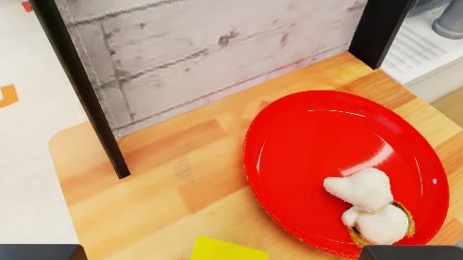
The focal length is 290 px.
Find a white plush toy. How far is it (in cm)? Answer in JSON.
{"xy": [388, 215], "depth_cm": 22.2}
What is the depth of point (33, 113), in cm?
108.8
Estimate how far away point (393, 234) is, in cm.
22.0
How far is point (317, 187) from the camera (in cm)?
26.6
